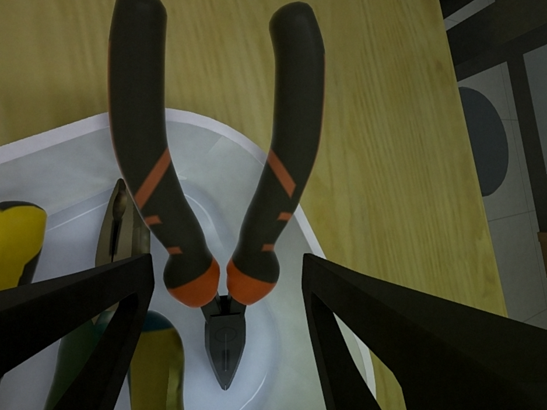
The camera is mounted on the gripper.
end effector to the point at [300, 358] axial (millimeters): 22
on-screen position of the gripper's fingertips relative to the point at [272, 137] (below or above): below
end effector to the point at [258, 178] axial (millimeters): 20
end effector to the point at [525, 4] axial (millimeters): 218
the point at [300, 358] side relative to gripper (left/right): right
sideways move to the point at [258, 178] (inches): right by 0.4
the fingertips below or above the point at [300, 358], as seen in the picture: above
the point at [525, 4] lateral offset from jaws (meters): right by 0.277
